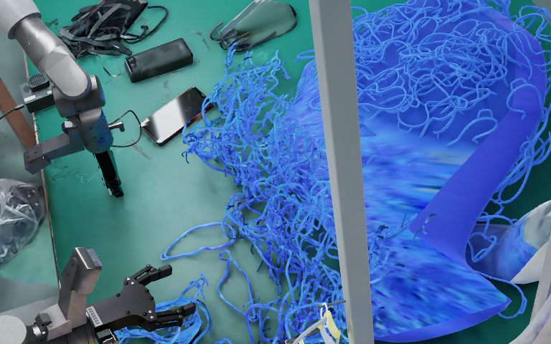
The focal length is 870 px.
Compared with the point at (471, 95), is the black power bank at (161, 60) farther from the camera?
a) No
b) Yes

b

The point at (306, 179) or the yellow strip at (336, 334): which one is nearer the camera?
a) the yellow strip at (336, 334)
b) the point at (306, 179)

a

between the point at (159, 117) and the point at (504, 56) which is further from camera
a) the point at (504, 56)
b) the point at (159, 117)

b

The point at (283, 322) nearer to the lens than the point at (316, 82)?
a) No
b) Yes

b

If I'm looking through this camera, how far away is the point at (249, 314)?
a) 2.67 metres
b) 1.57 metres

b

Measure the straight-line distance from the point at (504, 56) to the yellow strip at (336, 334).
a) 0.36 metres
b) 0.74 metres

b

